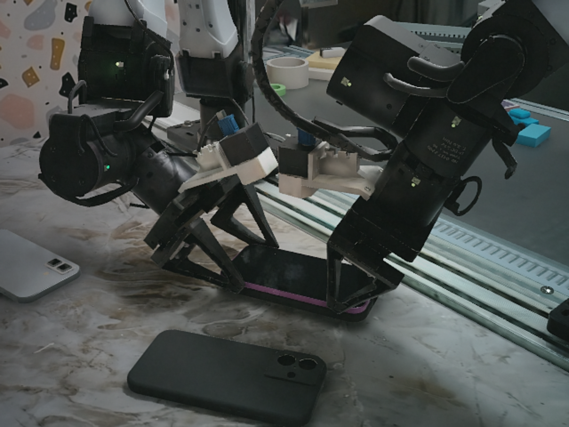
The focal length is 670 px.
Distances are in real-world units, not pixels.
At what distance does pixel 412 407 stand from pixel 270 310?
6.66 inches

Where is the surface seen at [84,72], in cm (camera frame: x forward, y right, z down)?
(63.1, -18.7, -13.2)

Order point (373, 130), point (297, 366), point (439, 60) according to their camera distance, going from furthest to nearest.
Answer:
1. point (373, 130)
2. point (297, 366)
3. point (439, 60)

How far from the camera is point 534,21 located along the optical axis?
1.442ft

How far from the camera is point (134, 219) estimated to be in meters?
0.79

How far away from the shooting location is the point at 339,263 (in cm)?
56.1

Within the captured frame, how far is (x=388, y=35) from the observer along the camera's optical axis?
49.5 centimetres

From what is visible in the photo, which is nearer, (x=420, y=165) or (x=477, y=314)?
(x=420, y=165)

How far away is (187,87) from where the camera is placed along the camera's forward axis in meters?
0.87

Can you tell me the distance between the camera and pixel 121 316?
0.62m

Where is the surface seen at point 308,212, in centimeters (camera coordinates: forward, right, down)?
(80.6, 2.9, -0.2)

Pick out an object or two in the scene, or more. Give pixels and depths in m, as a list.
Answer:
- grey phone (29,272): 0.670 m
- blue block (532,134): 0.993 m

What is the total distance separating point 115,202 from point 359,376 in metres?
0.42

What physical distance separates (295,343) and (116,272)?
0.704ft

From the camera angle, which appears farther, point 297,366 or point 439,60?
point 297,366

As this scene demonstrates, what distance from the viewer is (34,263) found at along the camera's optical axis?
68.5 cm

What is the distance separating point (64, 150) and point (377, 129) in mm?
269

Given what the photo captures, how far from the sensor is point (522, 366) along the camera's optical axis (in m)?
0.56
